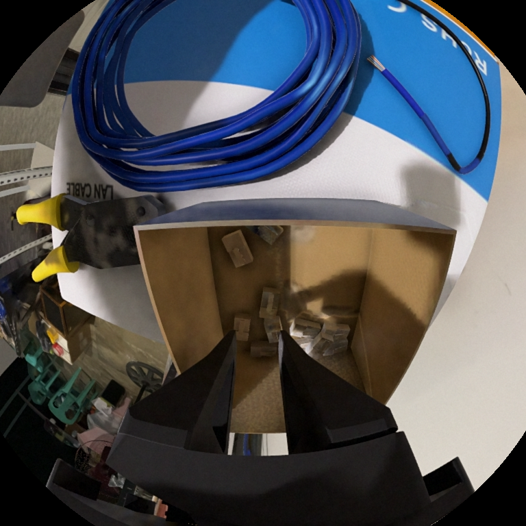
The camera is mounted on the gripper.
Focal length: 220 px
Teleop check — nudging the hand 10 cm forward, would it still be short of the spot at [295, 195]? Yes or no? No
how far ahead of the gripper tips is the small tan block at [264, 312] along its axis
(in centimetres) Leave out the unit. 3.6
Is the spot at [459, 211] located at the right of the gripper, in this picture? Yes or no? Yes
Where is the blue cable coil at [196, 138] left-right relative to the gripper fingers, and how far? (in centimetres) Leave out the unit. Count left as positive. 3.2
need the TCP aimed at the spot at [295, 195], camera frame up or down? up
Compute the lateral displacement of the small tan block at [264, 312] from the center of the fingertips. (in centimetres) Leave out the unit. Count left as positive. -0.5
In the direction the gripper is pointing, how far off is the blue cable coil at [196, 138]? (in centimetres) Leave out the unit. 2.7
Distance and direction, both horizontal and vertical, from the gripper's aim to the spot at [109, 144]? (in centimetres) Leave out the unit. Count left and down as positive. (9.4, -11.4)
